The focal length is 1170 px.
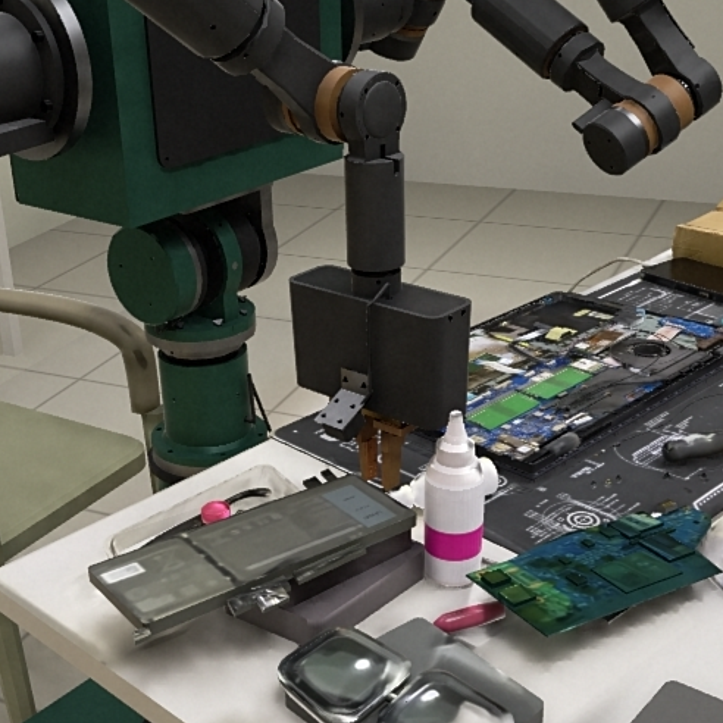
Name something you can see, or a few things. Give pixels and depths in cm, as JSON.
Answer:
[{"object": "circuit board", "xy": [667, 554], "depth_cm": 79.7}, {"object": "grey laptop battery", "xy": [196, 587], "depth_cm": 70.6}]

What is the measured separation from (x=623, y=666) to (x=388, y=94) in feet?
1.312

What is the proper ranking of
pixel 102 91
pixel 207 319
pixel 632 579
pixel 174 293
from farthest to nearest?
pixel 207 319 → pixel 174 293 → pixel 102 91 → pixel 632 579

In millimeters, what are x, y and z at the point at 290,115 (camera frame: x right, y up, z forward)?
(-51, 174, 827)

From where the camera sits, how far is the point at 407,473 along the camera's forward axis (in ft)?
3.120

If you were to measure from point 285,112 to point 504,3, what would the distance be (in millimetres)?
584

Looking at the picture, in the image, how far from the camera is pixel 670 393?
106.4 centimetres

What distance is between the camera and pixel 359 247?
0.822 meters

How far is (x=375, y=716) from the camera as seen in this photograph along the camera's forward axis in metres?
0.664

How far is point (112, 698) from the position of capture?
158.8 cm

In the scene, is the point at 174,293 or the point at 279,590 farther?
the point at 174,293

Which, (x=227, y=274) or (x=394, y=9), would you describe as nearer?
(x=227, y=274)

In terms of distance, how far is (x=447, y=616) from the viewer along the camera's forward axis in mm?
751

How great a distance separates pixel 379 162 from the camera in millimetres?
797

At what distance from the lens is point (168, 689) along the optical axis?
0.704 m

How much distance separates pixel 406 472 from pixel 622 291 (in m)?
0.494

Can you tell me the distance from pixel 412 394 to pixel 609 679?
235 millimetres

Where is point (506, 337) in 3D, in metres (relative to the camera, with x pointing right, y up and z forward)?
(0.146, 0.024, 1.196)
